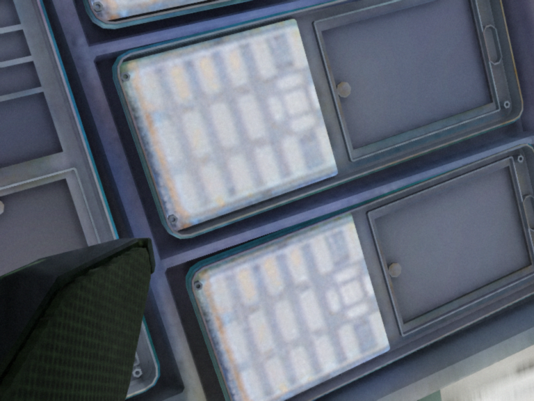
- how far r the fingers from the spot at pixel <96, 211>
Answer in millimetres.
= 126
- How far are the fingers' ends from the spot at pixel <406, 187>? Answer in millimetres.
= 130
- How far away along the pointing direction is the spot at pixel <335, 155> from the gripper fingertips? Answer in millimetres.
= 120
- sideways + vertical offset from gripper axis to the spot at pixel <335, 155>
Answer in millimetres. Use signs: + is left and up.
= (+16, -37)
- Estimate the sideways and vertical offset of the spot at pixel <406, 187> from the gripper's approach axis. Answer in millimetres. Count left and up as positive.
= (-7, -49)
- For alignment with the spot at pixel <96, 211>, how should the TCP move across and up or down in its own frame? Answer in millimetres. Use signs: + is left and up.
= (+83, -40)
